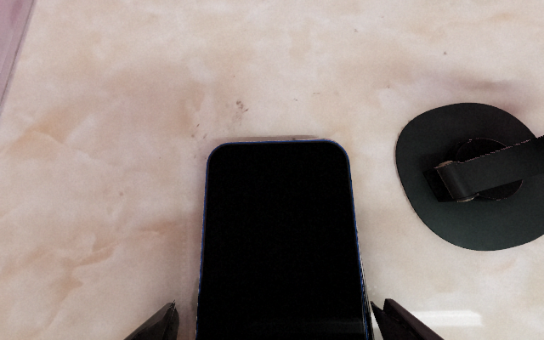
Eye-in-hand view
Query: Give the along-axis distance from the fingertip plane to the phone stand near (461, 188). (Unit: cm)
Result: 2.3cm along the approach axis.
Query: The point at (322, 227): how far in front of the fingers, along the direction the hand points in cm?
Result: Around 1.2cm forward.
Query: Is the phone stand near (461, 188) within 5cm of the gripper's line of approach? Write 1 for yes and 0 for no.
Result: 0
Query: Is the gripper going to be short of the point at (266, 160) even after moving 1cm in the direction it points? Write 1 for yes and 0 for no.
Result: 1
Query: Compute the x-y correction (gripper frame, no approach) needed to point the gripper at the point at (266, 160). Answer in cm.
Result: It's 0.6cm left and 6.5cm up in the gripper's frame.
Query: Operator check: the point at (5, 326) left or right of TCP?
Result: Looks like left.
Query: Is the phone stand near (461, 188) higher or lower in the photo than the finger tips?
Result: In the photo, the phone stand near (461, 188) appears higher than the finger tips.
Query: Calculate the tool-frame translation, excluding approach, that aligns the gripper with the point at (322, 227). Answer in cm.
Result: Aligning the claw with the point at (322, 227) in the tool frame takes 2.0cm right and 3.8cm up.
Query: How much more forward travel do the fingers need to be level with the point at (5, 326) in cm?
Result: The point at (5, 326) is 0.9cm ahead.
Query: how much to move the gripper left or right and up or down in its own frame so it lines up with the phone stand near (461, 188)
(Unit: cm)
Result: Go 8.9cm right and 5.3cm up.
